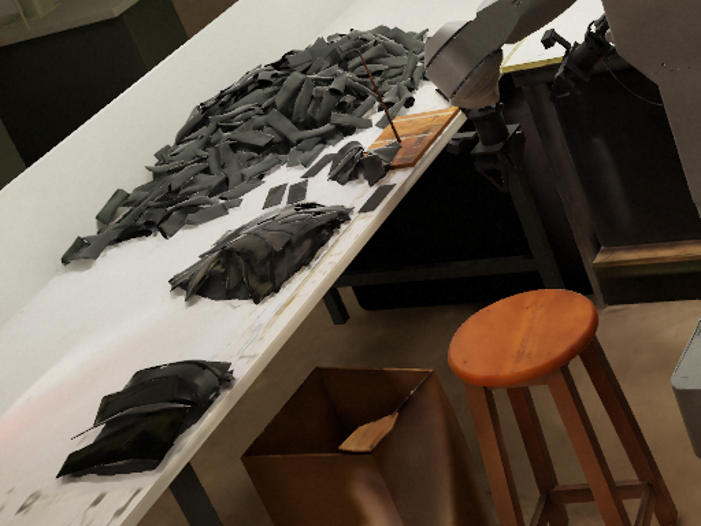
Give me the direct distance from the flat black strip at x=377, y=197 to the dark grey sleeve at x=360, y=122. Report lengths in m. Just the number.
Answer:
0.47
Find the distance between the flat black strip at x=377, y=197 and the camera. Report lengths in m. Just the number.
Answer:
2.86
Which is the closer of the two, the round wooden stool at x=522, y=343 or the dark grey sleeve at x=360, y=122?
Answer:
round wooden stool
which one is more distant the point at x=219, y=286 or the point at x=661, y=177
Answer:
point at x=661, y=177
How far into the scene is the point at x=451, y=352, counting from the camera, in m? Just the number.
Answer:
2.51
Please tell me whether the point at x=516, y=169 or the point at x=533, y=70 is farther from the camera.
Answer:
point at x=533, y=70
